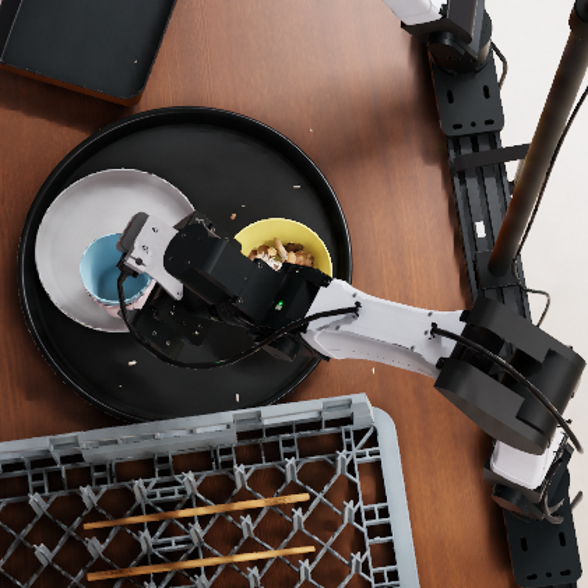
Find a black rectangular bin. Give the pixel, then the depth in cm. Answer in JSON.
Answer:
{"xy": [70, 2], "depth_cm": 247.5}

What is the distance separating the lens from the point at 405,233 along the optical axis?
7.880 ft

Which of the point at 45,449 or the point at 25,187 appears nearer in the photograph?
the point at 45,449

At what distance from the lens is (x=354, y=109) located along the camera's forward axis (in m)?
2.441

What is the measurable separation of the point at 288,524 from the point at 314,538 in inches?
1.69

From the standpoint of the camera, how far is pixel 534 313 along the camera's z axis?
314.1 centimetres

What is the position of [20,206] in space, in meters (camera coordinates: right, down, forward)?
(-0.302, -0.097, 2.415)

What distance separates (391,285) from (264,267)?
1.126ft

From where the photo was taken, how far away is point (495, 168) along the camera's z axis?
2.407 meters

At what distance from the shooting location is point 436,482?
7.637ft

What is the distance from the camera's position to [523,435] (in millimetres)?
1896

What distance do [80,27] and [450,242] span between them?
48.4cm

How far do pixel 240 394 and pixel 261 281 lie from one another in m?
0.307

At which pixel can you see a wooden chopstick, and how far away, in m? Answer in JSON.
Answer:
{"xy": [278, 500], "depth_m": 2.287}

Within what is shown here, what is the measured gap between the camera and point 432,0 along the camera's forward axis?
2.256 metres

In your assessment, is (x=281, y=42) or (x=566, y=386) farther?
(x=281, y=42)

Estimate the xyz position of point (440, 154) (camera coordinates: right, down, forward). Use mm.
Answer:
(162, -155, 2426)

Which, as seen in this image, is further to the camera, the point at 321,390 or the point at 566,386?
the point at 321,390

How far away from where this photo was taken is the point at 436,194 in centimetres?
241.3
